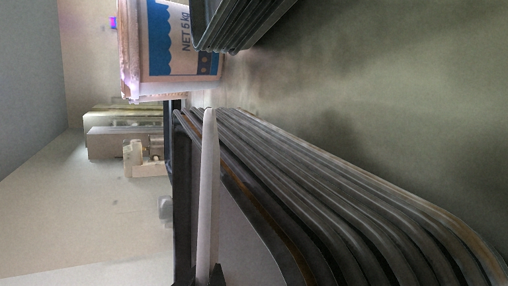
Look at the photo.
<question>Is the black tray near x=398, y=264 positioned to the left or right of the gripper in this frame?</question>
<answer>right</answer>
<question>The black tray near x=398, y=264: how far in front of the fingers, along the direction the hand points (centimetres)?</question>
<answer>approx. 2.7 cm</answer>
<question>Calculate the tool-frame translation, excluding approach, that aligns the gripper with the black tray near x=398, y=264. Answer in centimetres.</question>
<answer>right 6.8 cm, then down 1.5 cm</answer>
